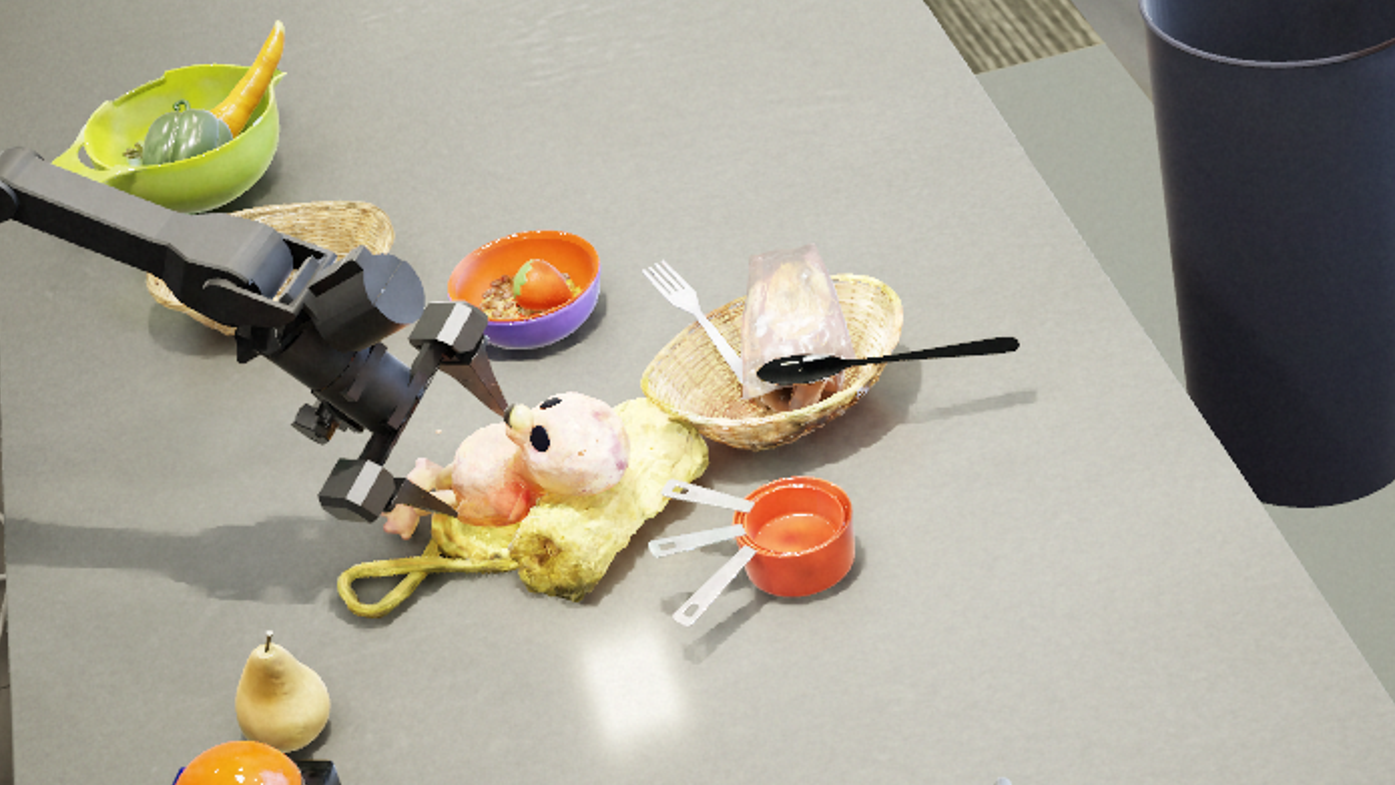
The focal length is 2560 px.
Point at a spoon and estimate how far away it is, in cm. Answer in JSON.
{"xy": [791, 364], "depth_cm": 207.3}
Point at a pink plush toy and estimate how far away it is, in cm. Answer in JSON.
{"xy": [559, 440], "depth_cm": 193.2}
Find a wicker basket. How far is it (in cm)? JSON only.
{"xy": [695, 374], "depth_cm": 214.5}
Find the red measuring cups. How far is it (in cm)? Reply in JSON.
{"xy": [811, 573], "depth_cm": 193.6}
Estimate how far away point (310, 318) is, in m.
1.882
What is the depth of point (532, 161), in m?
2.515
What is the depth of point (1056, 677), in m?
1.851
